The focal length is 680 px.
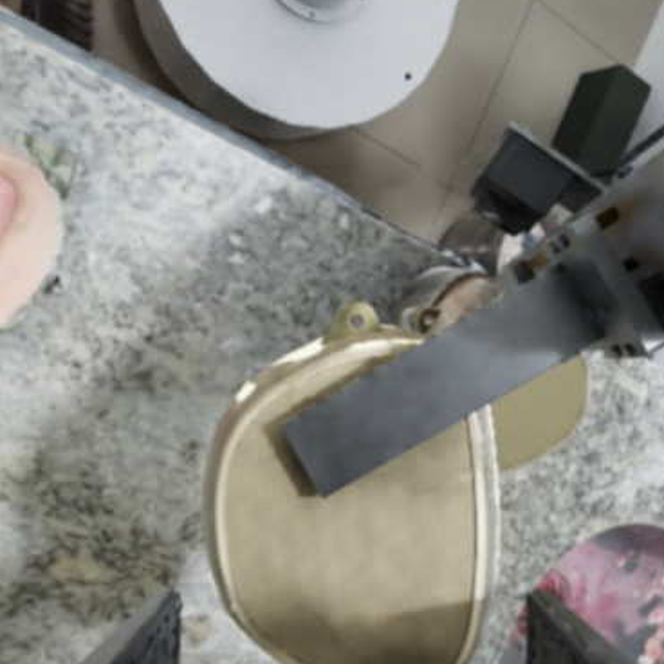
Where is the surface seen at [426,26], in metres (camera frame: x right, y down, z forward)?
(0.158, -0.510, 1.140)

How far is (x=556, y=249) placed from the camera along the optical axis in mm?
181

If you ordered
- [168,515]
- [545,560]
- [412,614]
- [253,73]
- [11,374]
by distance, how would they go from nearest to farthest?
[412,614] → [11,374] → [168,515] → [545,560] → [253,73]

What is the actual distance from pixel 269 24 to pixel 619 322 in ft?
3.306

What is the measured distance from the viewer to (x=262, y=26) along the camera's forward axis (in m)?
1.045

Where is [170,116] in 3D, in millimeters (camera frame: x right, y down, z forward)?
(-76, -101, 322)

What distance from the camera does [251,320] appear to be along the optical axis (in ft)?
1.160

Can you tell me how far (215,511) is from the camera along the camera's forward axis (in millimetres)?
194

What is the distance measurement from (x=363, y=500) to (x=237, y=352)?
6.85 inches

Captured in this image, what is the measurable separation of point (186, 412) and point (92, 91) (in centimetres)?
15.8

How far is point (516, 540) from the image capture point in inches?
17.48

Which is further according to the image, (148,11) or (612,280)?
(148,11)

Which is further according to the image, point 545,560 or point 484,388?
point 545,560

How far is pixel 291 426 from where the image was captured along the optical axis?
18.8cm

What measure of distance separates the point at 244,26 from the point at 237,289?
2.690 ft

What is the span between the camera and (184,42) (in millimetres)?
1009

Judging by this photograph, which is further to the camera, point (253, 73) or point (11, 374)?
point (253, 73)

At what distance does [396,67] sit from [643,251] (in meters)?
1.049

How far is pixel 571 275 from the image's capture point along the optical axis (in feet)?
0.604

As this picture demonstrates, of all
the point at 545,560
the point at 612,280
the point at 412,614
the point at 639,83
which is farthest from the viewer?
the point at 639,83

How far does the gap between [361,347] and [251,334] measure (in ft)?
0.544

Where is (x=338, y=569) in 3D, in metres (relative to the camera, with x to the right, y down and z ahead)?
(0.002, 0.067, 0.193)

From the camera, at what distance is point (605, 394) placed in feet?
1.477
